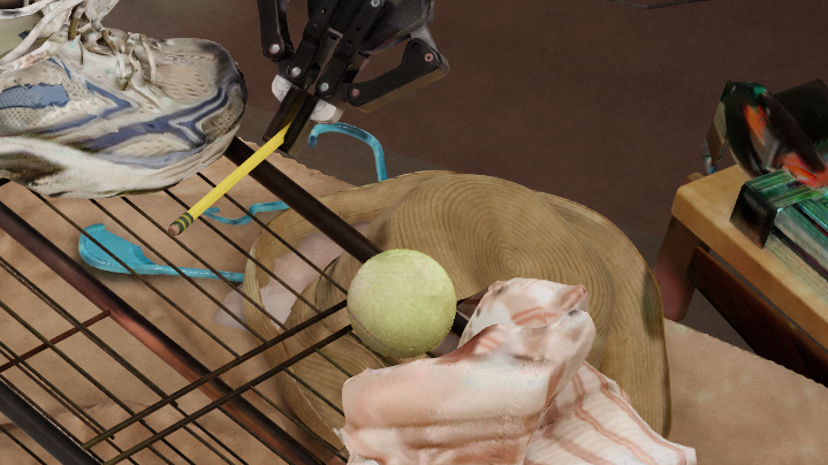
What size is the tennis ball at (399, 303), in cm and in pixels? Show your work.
Real span ≈ 6.4 cm
Opposite edges: (346, 303), (456, 303)
Span in the image = 456 - 346 = 110 px
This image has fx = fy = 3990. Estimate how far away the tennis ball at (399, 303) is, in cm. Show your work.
Distance = focal length · real span / span in the image = 3990 · 6.4 / 110 = 232.1 cm
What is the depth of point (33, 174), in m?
2.37
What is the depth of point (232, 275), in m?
2.85
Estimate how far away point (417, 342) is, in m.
2.33
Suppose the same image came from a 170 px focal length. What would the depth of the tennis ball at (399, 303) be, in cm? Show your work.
Distance = focal length · real span / span in the image = 170 · 6.4 / 110 = 9.9 cm
